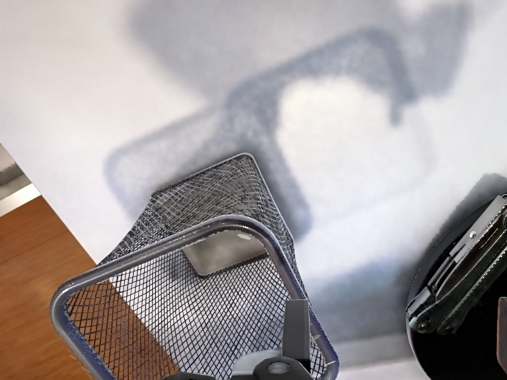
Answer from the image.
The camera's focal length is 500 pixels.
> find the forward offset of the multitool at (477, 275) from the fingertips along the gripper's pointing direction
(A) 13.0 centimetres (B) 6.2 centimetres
A
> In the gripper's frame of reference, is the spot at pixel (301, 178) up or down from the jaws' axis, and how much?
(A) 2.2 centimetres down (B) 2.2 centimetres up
B
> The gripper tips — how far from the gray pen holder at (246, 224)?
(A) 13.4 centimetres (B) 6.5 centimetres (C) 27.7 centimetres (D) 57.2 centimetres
B
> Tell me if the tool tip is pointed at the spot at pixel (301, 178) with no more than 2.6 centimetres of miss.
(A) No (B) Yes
A
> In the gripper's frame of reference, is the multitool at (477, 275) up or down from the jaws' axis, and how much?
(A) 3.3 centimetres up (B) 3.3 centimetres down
B
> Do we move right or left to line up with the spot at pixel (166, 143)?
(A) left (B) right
A
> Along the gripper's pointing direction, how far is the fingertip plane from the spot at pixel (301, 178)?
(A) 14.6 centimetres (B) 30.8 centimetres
A
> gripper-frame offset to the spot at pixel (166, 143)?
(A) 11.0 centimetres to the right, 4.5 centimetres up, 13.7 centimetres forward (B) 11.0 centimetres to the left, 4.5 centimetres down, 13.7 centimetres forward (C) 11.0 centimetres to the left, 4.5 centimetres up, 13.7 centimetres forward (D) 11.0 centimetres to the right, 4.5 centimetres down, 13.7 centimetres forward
C
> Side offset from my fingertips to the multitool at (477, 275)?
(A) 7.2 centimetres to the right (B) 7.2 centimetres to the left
A
